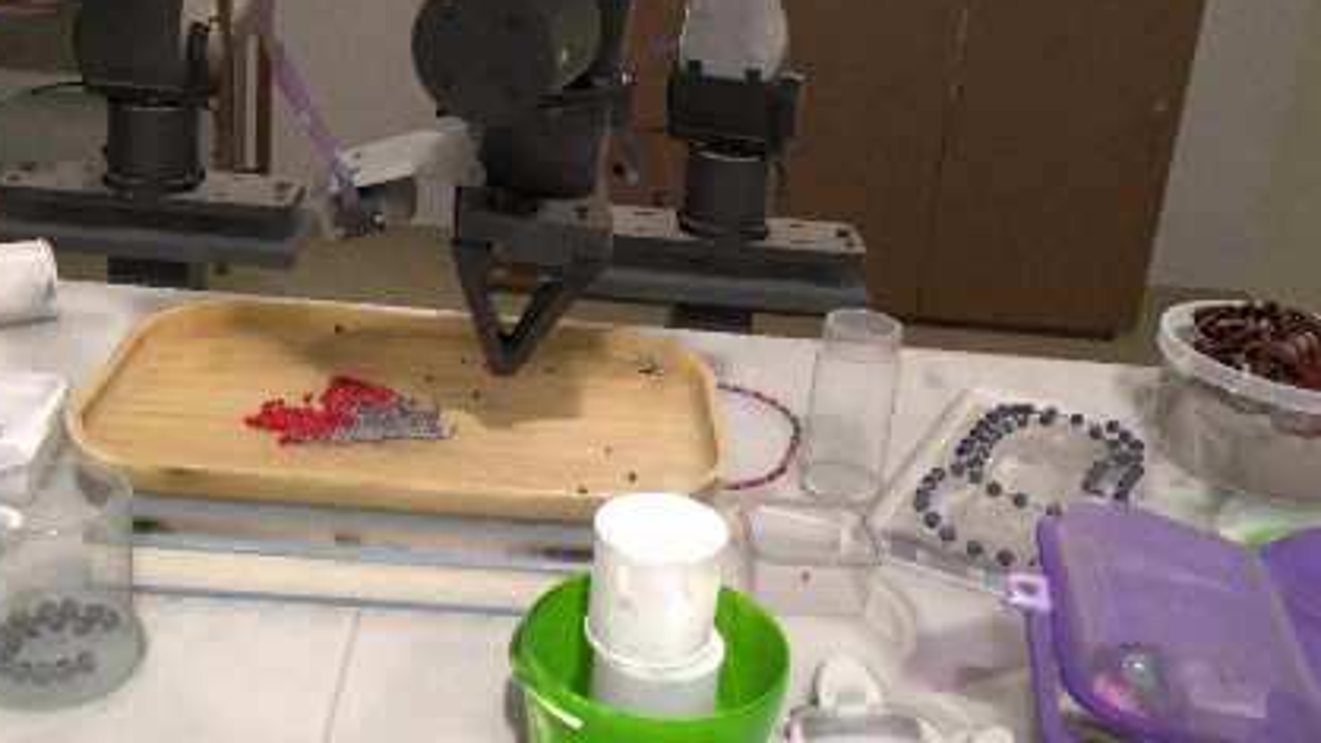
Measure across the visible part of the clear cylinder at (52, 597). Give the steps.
Actual size ≈ 9.3 cm
Edge pixels: (52, 462), (52, 708)
Size in the image = 708 - 462 = 246 px
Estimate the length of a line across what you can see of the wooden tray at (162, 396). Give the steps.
Actual size ≈ 31.9 cm
Edge pixels: (85, 390), (726, 434)
Size in the image = √((726 - 85)² + (434 - 390)²) = 643 px
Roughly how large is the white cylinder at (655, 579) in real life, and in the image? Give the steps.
Actual size ≈ 6.4 cm
Edge pixels: (647, 669), (664, 493)
Size in the image = √((664 - 647)² + (669 - 493)²) = 177 px
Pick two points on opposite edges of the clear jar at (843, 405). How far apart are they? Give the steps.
Actual size ≈ 4.3 cm
Edge pixels: (809, 400), (894, 413)
Size in the image = √((894 - 809)² + (413 - 400)²) = 86 px
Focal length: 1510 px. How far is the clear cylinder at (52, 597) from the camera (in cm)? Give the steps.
Distance = focal length · actual size / size in the image = 1510 · 9.3 / 246 = 57.1 cm
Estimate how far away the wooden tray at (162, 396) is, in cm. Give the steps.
Distance = focal length · actual size / size in the image = 1510 · 31.9 / 643 = 74.9 cm
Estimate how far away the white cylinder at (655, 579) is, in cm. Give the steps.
Distance = focal length · actual size / size in the image = 1510 · 6.4 / 177 = 54.6 cm
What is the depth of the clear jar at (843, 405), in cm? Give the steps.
Distance = focal length · actual size / size in the image = 1510 · 4.3 / 86 = 75.5 cm
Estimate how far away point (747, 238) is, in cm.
104.6
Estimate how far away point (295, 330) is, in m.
0.855
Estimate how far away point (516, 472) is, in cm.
71.5
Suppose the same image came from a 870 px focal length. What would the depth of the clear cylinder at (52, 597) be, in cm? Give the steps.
Distance = focal length · actual size / size in the image = 870 · 9.3 / 246 = 32.9 cm
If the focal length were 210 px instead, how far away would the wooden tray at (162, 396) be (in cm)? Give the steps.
Distance = focal length · actual size / size in the image = 210 · 31.9 / 643 = 10.4 cm
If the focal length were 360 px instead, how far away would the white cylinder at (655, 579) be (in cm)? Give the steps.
Distance = focal length · actual size / size in the image = 360 · 6.4 / 177 = 13.0 cm
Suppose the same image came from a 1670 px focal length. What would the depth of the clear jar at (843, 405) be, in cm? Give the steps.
Distance = focal length · actual size / size in the image = 1670 · 4.3 / 86 = 83.5 cm
